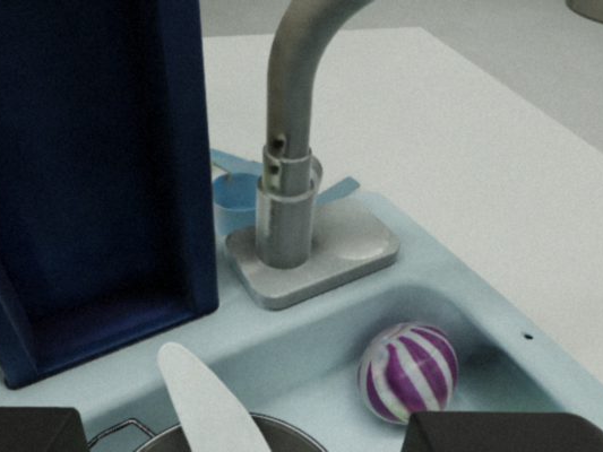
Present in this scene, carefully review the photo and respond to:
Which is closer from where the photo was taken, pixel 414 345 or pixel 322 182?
pixel 414 345

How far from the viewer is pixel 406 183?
1.635ft

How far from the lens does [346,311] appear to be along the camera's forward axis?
0.236 meters

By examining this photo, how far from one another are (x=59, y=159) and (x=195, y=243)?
6.0 centimetres

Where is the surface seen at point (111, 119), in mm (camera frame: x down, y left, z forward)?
(-40, 72, 174)

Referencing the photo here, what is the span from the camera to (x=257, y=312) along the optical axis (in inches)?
8.82

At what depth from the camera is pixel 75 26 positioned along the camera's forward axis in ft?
0.493

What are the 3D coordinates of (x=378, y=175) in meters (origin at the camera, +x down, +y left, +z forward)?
(-0.054, -0.083, 0.506)

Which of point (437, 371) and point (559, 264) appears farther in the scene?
point (559, 264)

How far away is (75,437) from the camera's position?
47 millimetres

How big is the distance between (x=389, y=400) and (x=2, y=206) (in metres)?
0.186

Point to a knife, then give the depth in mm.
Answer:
(199, 419), 167 mm

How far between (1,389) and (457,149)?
50.7cm

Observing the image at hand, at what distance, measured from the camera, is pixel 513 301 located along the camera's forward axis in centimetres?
38.4

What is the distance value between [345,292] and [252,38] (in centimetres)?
66.1

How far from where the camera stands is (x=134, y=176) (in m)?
0.193

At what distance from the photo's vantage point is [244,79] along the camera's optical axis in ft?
2.184

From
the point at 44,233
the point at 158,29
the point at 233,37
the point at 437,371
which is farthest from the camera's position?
the point at 233,37
